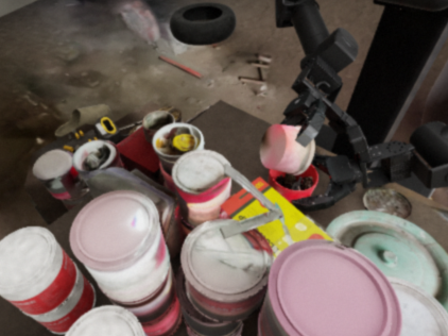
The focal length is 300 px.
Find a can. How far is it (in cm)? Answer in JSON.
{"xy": [122, 244], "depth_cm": 35.2}
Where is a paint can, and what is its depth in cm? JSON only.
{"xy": [67, 315], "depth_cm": 53.6}
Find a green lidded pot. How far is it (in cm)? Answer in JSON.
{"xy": [431, 247], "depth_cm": 54.0}
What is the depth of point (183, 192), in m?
0.51
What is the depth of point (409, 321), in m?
0.35
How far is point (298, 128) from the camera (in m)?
0.62
